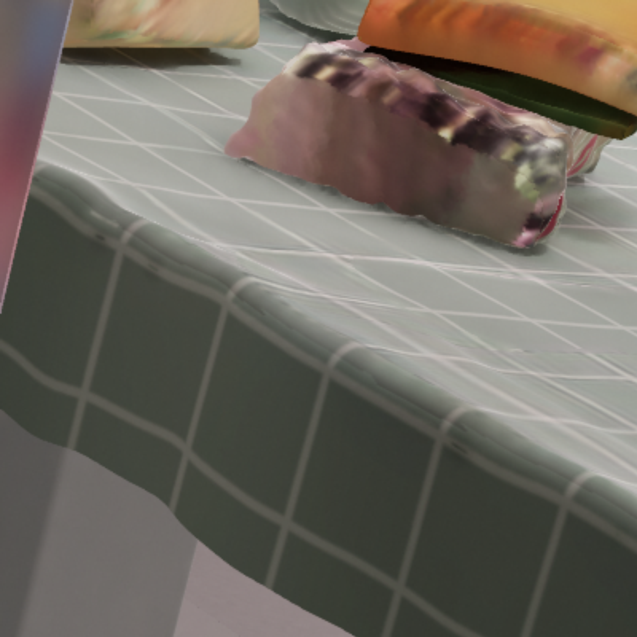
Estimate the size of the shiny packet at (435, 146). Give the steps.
True size: about 9.9 cm
Opposite edges: (263, 86), (565, 192)
Size in the image = sqrt((565 - 263)^2 + (192 - 86)^2) = 320 px
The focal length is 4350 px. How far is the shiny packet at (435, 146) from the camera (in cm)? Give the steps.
Distance = focal length * true size / size in the image = 4350 * 9.9 / 320 = 134.6 cm
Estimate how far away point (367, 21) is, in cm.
136.5
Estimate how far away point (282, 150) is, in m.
1.341
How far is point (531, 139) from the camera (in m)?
1.327
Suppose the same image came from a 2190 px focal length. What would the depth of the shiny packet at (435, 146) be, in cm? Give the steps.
Distance = focal length * true size / size in the image = 2190 * 9.9 / 320 = 67.8 cm
